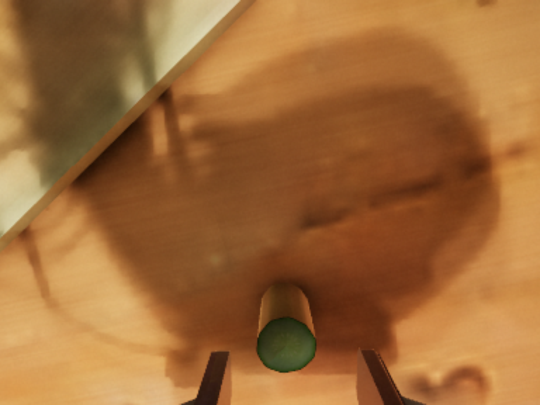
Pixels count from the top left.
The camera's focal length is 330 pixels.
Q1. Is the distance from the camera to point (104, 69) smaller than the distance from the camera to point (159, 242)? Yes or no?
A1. yes

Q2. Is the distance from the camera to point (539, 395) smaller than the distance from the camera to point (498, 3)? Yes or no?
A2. no

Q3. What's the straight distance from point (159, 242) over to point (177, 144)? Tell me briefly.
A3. The actual distance between point (159, 242) and point (177, 144) is close to 0.06 m.

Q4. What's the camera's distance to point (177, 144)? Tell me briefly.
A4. In this image, the depth of point (177, 144) is roughly 0.18 m.

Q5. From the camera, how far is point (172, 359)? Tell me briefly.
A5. Point (172, 359) is at a depth of 0.20 m.

